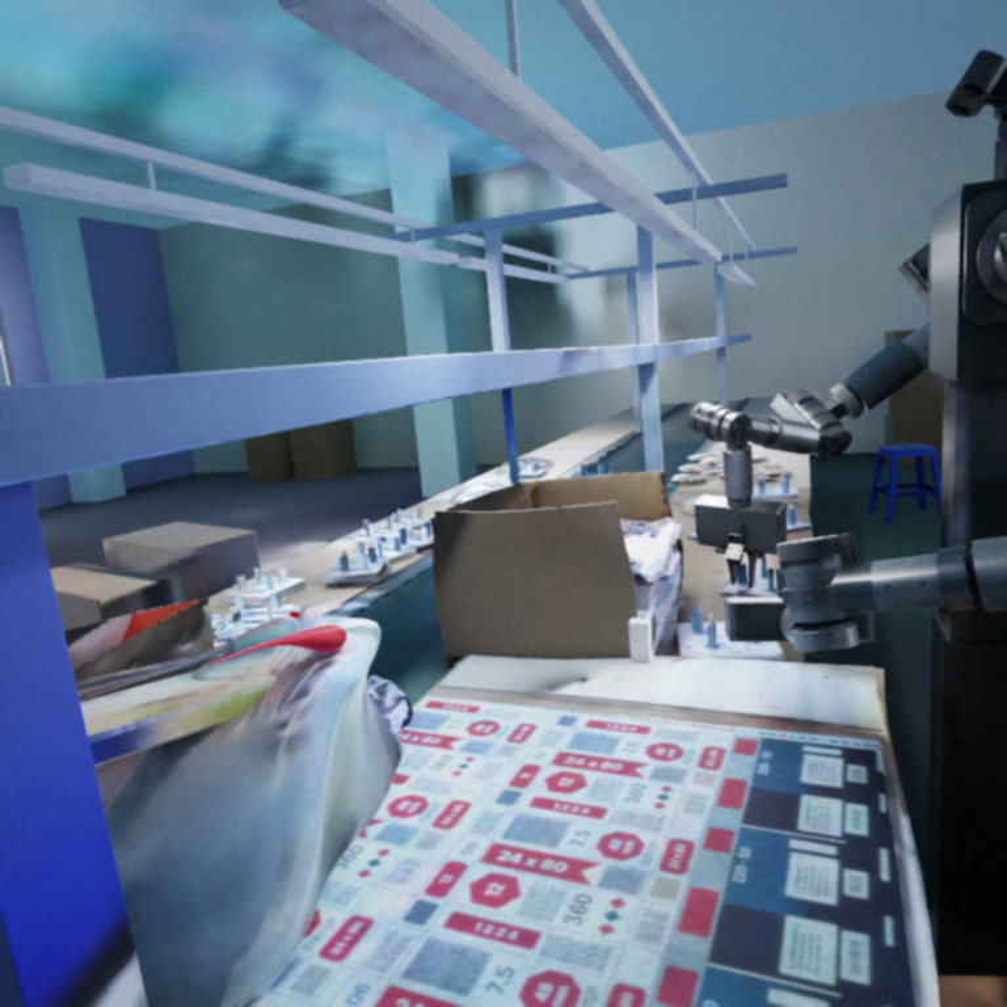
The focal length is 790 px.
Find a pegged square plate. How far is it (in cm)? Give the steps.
Position in the image: (359, 567)
Endpoints: (331, 566), (389, 563)
Size in pixels = √((389 - 331)² + (566 - 563)²) = 58 px
Actual size ≈ 13.9 cm
Depth = focal length × actual size / size in pixels = 790 × 13.9 / 58 = 189.3 cm
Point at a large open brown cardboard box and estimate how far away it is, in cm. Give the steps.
Position in the image: (538, 546)
Endpoints: (434, 577), (630, 565)
Size in pixels = √((630 - 434)² + (577 - 565)²) = 196 px
Actual size ≈ 30.6 cm
Depth = focal length × actual size / size in pixels = 790 × 30.6 / 196 = 123.3 cm
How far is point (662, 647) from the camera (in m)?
1.222
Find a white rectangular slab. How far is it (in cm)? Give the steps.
Position in the image: (626, 681)
Endpoints: (468, 657), (878, 699)
Size in pixels = √((878 - 468)² + (699 - 657)²) = 412 px
Actual size ≈ 57.0 cm
Depth = focal length × actual size / size in pixels = 790 × 57.0 / 412 = 109.3 cm
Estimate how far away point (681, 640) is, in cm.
125.7
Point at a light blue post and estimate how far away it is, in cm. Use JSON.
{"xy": [653, 429], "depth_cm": 233.2}
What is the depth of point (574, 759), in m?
0.885
